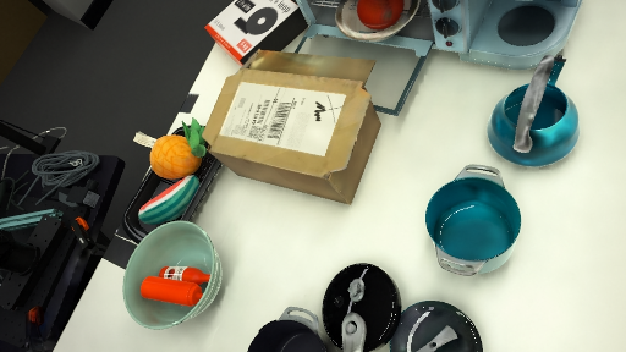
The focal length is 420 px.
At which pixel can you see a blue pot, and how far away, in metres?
[465, 212], 0.618 metres

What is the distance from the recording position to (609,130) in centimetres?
59.6

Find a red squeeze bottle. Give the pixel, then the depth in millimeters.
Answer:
(190, 292), 651 millimeters

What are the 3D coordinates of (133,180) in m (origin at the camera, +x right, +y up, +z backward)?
(-0.844, -0.020, -1.995)

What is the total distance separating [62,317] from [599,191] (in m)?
0.993

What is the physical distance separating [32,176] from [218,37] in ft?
2.058

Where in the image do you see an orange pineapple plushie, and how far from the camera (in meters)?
(179, 165), 0.771 meters

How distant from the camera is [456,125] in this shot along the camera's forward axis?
26.85 inches

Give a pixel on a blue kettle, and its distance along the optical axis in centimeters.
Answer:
(537, 117), 63.8 centimeters

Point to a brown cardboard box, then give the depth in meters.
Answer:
(325, 143), 0.613 meters

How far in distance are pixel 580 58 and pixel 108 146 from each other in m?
2.100

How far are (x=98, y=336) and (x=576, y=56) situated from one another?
928mm

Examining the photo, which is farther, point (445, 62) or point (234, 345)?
point (445, 62)

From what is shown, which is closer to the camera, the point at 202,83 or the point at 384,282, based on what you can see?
the point at 384,282

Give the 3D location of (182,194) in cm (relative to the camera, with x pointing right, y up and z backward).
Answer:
(-23.7, -3.5, -77.1)

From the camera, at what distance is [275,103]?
67.7cm

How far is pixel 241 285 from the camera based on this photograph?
0.698m

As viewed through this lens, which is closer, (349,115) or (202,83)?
(349,115)

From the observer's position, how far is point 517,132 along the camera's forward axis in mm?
544

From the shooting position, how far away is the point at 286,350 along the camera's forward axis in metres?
0.622

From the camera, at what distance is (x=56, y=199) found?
98.6 cm

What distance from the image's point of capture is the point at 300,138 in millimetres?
634

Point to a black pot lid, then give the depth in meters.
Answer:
(371, 313), 0.567 meters
